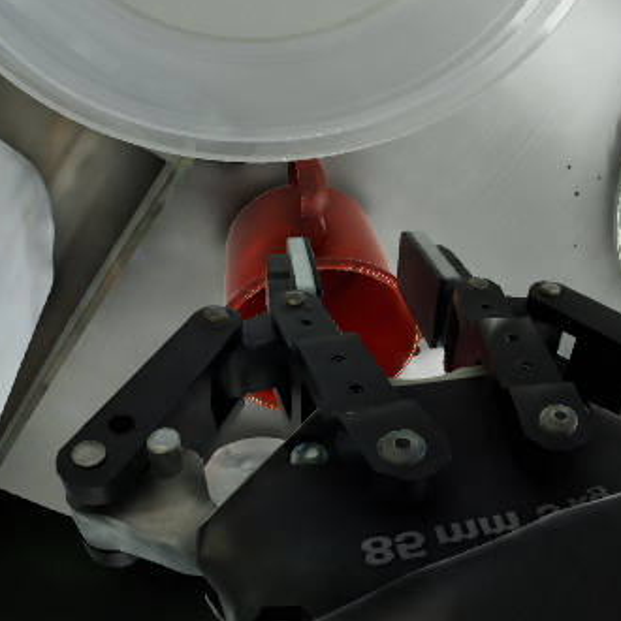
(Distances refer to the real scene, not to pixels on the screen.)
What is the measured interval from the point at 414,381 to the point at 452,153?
7.85 inches

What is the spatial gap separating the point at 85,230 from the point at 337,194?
0.440ft

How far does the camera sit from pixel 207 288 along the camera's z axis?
0.31 meters

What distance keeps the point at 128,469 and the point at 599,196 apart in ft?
1.05

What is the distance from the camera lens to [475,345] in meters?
0.11

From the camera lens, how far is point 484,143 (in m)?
0.27

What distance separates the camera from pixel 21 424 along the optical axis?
1.053 ft

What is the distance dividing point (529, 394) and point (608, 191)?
279 mm

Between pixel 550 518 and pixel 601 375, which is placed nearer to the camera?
pixel 550 518

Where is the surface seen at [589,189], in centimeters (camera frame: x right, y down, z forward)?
(17.5, -6.5, 30.0)

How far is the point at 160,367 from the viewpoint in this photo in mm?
103

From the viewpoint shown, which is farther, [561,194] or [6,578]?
[6,578]

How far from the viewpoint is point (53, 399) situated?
35.9cm

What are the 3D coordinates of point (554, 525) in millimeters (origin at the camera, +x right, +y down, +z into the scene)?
(22, 20, 43)

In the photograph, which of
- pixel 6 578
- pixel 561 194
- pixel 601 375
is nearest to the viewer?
pixel 601 375

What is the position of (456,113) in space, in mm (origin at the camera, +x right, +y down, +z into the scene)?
(77, -97, 257)

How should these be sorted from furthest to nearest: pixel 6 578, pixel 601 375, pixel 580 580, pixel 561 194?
pixel 6 578 → pixel 561 194 → pixel 601 375 → pixel 580 580

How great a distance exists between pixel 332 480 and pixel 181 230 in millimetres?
222

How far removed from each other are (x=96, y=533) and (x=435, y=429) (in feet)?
0.19

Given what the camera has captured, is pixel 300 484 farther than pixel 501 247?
No

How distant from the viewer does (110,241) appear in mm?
273

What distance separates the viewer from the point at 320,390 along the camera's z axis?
0.301ft

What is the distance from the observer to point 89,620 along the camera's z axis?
0.47m
